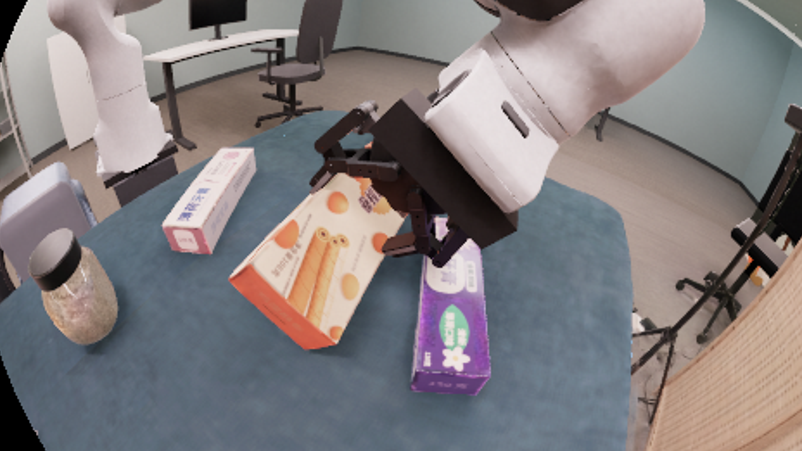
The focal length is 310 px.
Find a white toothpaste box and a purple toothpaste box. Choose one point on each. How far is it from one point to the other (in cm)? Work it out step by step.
White toothpaste box: at (197, 234), depth: about 28.0 cm
Purple toothpaste box: at (457, 292), depth: about 26.9 cm
Offset across the image: about 28.5 cm
Depth offset = 28.0 - 26.9 = 1.1 cm
Total distance = sqrt(offset across the image^2 + depth offset^2) = sqrt(28.5^2 + 1.1^2) = 28.5 cm
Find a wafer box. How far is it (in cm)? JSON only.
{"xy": [317, 299], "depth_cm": 21.8}
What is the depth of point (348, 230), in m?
0.273
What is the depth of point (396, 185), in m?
0.247
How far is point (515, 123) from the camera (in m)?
0.146
